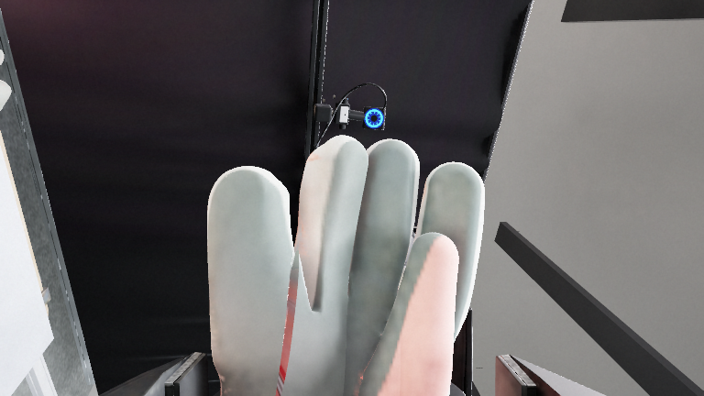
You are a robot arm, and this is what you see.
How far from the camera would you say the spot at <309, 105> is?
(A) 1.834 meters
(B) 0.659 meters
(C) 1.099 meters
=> (C) 1.099 meters
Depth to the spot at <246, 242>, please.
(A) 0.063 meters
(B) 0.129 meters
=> (B) 0.129 meters
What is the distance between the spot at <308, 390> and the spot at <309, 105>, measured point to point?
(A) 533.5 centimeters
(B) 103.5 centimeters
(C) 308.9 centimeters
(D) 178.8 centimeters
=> (B) 103.5 centimeters
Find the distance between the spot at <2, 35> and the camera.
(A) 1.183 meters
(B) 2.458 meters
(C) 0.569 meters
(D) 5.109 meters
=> (A) 1.183 meters
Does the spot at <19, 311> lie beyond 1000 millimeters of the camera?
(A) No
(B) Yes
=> (A) No
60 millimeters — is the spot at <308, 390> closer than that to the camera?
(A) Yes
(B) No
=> (B) No
